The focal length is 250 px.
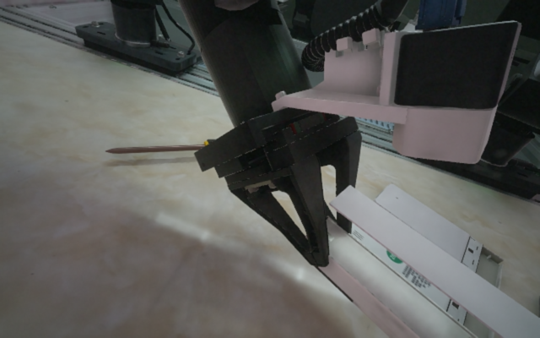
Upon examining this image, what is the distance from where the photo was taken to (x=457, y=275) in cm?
12.8

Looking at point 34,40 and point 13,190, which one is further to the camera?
point 34,40

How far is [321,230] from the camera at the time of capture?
0.487 ft

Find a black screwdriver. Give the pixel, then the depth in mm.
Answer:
(126,151), 254 mm

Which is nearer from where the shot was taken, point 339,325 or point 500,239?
point 339,325

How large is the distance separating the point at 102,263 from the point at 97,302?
28 millimetres

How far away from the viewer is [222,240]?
0.22m

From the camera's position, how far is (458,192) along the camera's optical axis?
354 mm

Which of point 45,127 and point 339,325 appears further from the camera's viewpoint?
point 45,127

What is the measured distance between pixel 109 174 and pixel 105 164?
0.02 meters

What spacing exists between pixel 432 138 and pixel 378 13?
0.05 meters

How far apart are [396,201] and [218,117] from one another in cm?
25.9

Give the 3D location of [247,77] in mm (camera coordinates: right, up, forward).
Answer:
(-12, 51, 138)

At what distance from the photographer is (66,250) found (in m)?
0.18

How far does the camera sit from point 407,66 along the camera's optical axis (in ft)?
0.30

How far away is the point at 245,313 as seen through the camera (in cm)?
18.0

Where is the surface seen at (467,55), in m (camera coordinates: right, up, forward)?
(0.062, 0.036, 0.079)

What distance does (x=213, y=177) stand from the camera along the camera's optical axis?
273mm
